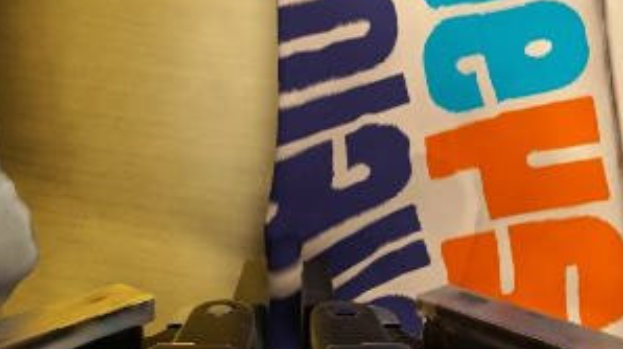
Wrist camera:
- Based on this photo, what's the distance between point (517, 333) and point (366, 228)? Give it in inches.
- It comes to 2.4 inches.
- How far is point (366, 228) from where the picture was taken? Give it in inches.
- Roughly 5.2 inches.
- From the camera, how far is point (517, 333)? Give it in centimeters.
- Close to 7.4 centimeters.
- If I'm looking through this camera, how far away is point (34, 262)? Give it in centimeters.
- It's about 9.8 centimeters away.
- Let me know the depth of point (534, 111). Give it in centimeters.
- Roughly 13.3 centimeters.
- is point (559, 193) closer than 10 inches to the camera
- yes
